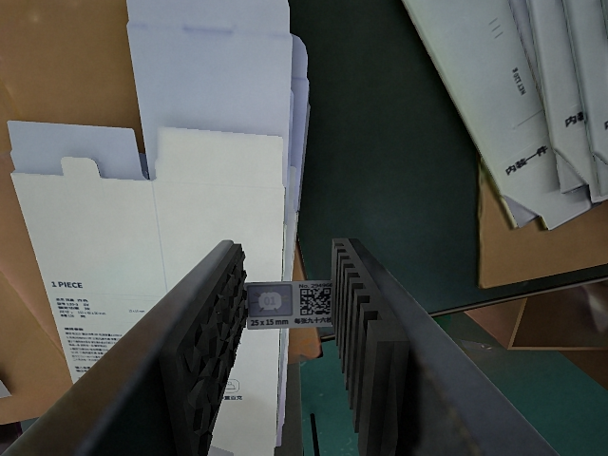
Which one is deeper in the image, the small sticker near (271, 309) or the brown cardboard mat near (500, 237)?
Answer: the brown cardboard mat
Which one is deeper in the image, the point at (91, 72) or the point at (486, 273)?
Answer: the point at (486, 273)
Which one is deeper in the image, the point at (547, 329) or the point at (129, 161)?
Answer: the point at (547, 329)
Which one is deeper in the image, the point at (3, 429) or the point at (354, 240)?
Answer: the point at (3, 429)
how far away is the point at (415, 37) from the camera in this shot
[metres]
Answer: about 0.132 m
I want to know how far the point at (91, 72) is from the brown cardboard mat near (500, 237). [metres]
Answer: about 0.253 m
